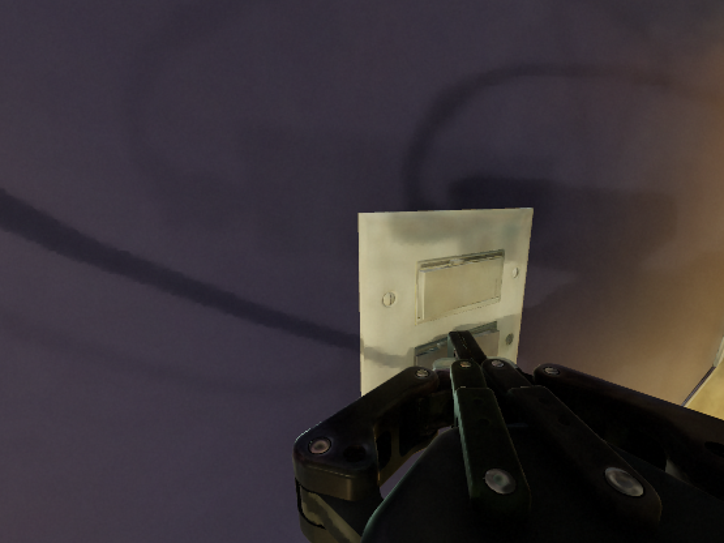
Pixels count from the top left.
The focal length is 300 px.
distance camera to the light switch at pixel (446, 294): 154 mm
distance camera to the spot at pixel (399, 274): 140 mm
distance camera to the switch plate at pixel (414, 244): 141 mm
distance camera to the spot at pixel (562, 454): 66 mm
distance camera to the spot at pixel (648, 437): 88 mm
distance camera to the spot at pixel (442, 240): 150 mm
